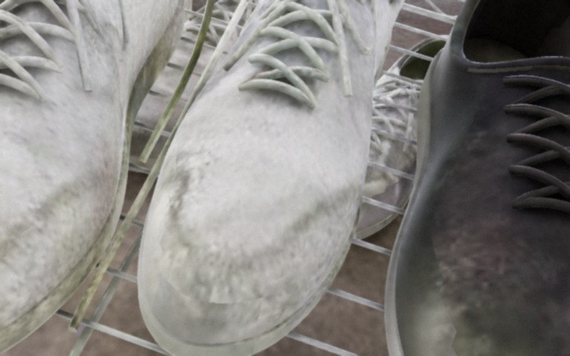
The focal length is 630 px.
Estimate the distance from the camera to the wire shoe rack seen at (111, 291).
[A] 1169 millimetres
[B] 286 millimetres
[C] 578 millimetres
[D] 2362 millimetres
B
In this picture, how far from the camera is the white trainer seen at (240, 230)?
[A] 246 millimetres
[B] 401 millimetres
A
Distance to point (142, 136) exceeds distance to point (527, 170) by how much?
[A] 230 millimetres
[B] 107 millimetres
A
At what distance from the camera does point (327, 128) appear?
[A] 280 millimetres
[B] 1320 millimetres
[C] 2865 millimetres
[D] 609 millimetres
A
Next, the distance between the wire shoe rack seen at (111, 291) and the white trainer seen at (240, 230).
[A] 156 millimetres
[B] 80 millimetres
B
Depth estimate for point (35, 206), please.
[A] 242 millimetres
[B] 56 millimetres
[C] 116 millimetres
A
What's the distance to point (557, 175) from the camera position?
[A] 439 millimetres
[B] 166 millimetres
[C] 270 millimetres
C
